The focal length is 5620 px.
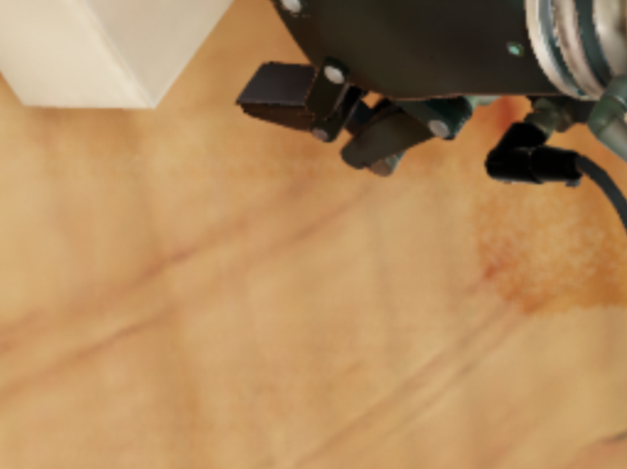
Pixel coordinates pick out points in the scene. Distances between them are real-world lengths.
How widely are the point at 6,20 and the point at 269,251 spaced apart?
0.177 metres

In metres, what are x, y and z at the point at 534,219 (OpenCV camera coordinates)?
(0.085, -0.006, 2.152)

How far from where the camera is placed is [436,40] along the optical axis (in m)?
1.788

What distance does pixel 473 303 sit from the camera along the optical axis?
212.7 cm

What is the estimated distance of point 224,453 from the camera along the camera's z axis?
2.029 metres

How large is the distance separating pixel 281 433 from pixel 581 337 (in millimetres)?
173

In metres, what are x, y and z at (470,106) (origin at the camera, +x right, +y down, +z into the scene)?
(0.052, -0.042, 1.843)

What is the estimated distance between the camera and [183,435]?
2.012 m

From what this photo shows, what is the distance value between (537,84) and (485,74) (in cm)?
1.9

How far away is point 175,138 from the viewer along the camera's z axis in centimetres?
200.4

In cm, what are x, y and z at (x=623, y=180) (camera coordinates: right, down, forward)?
(12.1, -2.1, 219.0)

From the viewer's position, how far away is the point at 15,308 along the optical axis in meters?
1.948

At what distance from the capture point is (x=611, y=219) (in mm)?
2186

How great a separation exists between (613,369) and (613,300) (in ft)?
0.088

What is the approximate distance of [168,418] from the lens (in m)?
2.006

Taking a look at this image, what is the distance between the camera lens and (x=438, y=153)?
2110 mm
